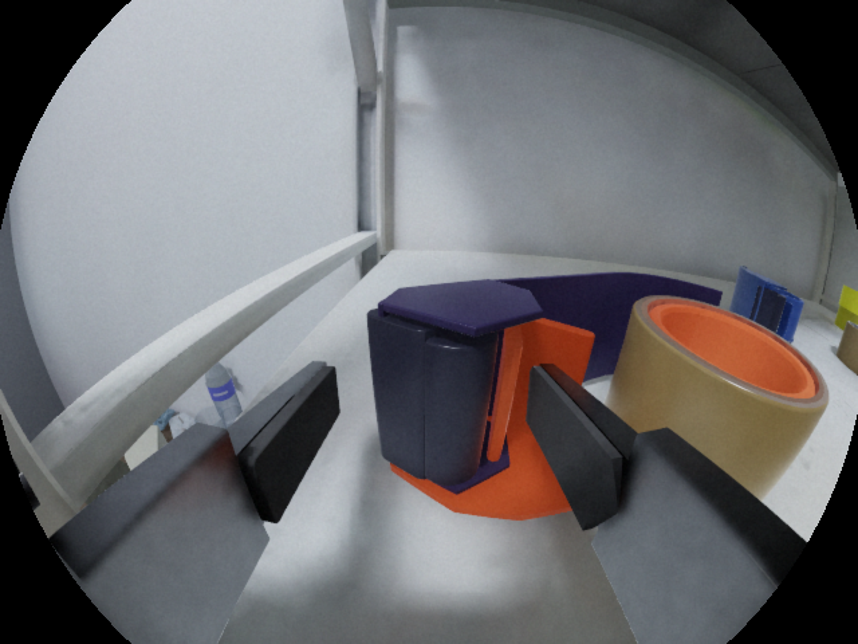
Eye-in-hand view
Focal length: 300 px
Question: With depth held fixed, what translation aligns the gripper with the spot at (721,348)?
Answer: Right: 5.0 inches, then up: 0.2 inches.

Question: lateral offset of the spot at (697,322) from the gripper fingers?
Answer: Right: 4.5 inches.

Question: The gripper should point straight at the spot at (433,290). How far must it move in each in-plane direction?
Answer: Right: 0.0 inches, then up: 1.0 inches.

